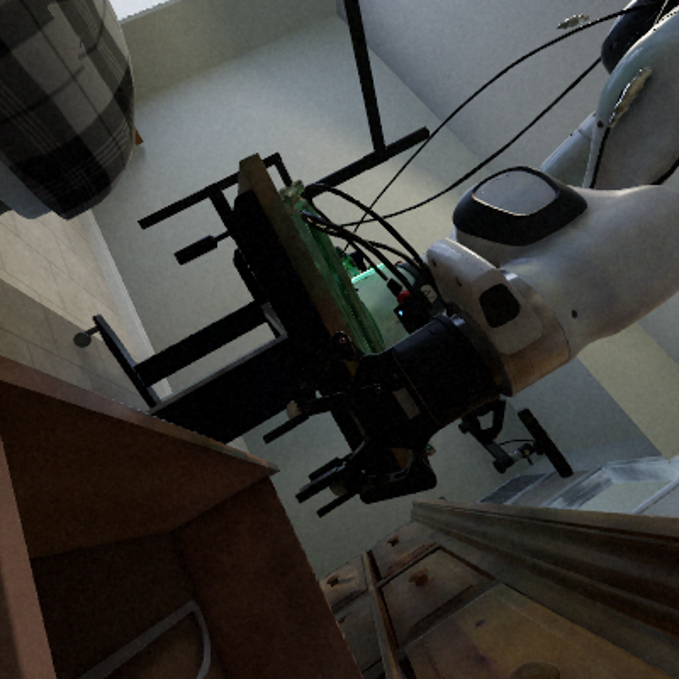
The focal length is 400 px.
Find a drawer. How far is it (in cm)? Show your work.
Position in the image: (437, 591)
Edge pixels: (390, 617), (464, 564)
Span in the image = sqrt((464 - 390)**2 + (617 - 564)**2) = 91 px
Real span ~ 15.8 cm
Depth = focal length * real span / span in the image = 400 * 15.8 / 91 = 69.5 cm
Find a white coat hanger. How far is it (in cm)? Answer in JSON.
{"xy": [140, 644], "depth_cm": 36.7}
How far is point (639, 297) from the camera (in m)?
0.268
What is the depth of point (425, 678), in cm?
41.2
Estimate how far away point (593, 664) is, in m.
0.292
